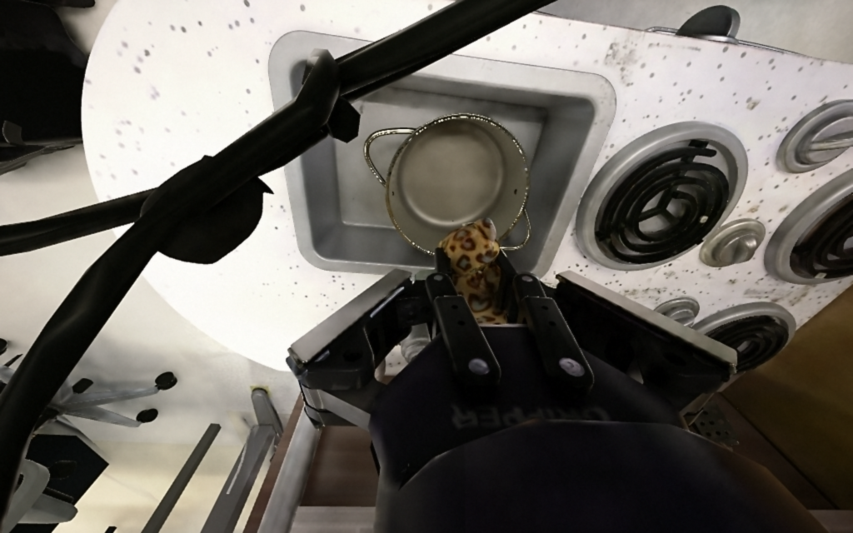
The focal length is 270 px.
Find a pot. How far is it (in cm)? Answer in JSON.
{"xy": [428, 202], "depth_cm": 30.4}
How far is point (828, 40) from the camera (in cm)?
62.6
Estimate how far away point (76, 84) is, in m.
0.583
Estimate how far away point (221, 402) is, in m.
1.376
